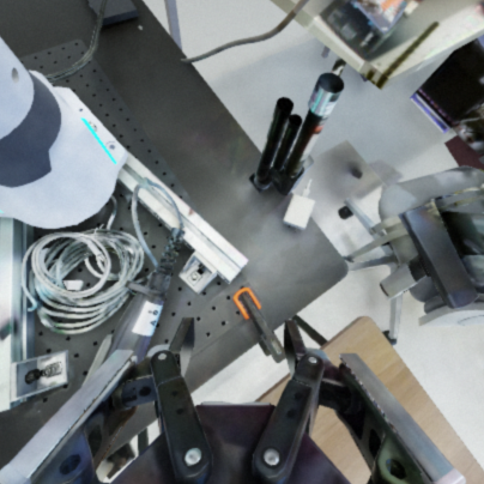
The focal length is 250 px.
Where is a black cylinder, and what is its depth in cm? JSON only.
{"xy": [129, 331], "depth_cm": 29.4}
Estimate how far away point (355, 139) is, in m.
1.484
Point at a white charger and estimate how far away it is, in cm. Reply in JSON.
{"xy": [301, 213], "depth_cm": 39.9}
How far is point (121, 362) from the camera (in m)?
0.119
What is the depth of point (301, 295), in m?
0.388
